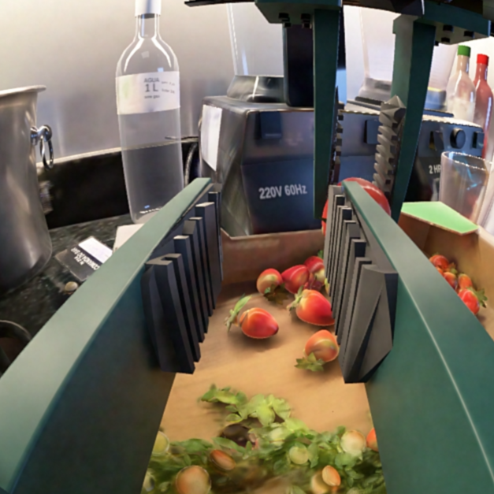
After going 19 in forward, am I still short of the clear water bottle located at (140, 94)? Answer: no
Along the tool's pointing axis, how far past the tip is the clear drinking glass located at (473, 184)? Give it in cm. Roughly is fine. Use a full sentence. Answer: The approach depth from the fingertips to the clear drinking glass located at (473, 184) is about 20 cm.
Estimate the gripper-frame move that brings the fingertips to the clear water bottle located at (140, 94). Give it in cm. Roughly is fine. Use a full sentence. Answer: Measured from the fingertips in the gripper's own frame, the clear water bottle located at (140, 94) lies 16 cm left, 5 cm up and 27 cm forward.
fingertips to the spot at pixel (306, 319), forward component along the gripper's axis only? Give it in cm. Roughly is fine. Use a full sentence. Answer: The gripper's remaining advance to be level with the spot at pixel (306, 319) is 11 cm.
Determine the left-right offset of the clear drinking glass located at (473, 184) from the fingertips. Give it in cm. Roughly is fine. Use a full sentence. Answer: Lining my fingers up with the clear drinking glass located at (473, 184) takes a sideways move of 20 cm right.
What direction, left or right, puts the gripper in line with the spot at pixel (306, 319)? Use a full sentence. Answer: Measured against the claw, the spot at pixel (306, 319) lies right.
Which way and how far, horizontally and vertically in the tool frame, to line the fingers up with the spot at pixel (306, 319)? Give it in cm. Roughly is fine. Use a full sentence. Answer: Aligning the claw with the spot at pixel (306, 319) in the end effector's frame takes 2 cm right and 13 cm down.
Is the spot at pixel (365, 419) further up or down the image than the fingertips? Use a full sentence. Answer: The spot at pixel (365, 419) is further down in the image.
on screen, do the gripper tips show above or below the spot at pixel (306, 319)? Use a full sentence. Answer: The gripper tips appear above the spot at pixel (306, 319) in the shot.
